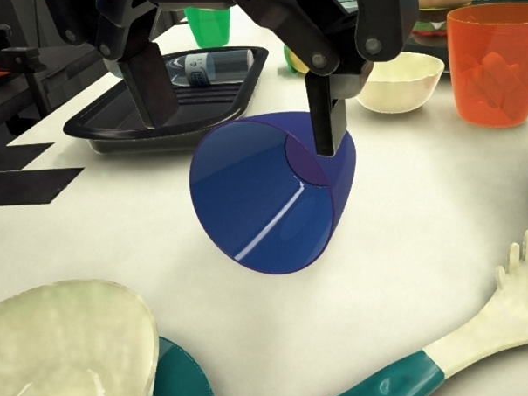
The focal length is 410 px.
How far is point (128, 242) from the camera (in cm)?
24.0
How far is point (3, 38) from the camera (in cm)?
63.7
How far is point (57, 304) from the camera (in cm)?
15.7
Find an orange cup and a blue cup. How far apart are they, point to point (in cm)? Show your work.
Orange cup: pixel (497, 49), depth ≈ 27.6 cm
Blue cup: pixel (236, 167), depth ≈ 23.8 cm
Offset across the image ≈ 18.7 cm
Depth offset = 27.6 − 23.8 = 3.8 cm
Straight-line distance = √(offset across the image² + depth offset²) = √(18.7² + 3.8²) = 19.1 cm
